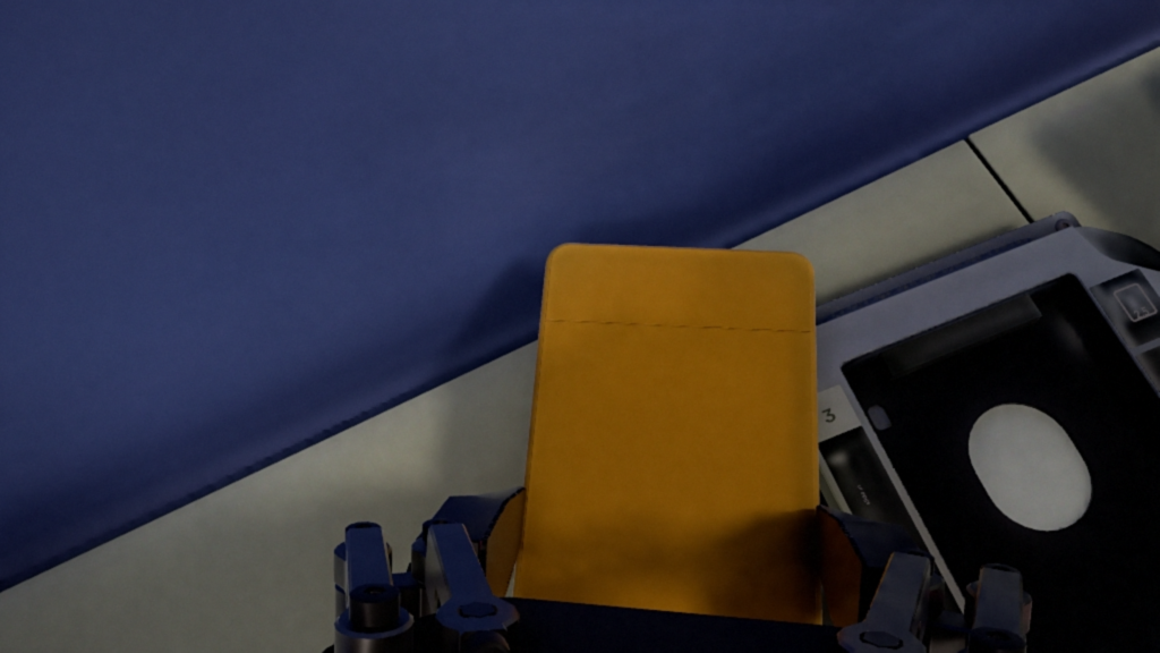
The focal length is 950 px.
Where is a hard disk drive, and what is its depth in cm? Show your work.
Pixel: (1024, 482)
Edges: (992, 408), (1067, 526)
Size in pixels = sqrt((1067 - 992)**2 + (526 - 408)**2) = 140 px
Physical size ~ 3.6 cm
Distance = focal length * physical size / size in pixels = 950 * 3.6 / 140 = 24.4 cm
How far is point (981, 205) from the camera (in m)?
0.312
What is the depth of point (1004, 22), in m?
0.288
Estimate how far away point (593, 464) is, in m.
0.226
